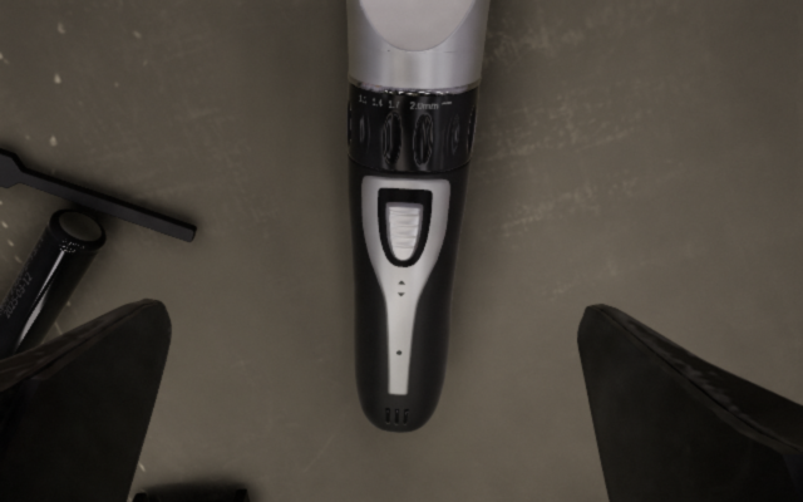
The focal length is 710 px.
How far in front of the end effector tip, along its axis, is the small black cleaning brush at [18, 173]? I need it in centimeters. 8.1
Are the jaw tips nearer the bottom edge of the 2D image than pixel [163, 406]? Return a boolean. False
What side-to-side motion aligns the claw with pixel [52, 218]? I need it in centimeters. 10.7 left
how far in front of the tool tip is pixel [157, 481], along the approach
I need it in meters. 0.030
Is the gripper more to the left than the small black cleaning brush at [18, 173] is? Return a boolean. False
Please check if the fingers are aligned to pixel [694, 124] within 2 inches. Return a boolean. False
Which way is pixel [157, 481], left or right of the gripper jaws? left
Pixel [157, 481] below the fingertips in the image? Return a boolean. True
